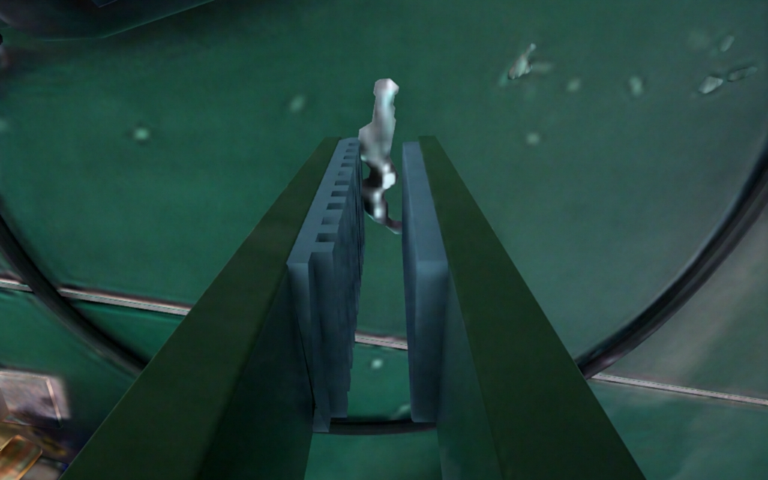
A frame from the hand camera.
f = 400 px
Is the black cord near (657, 321) less than 36 centimetres away from the gripper tips or not? (yes/no)
yes
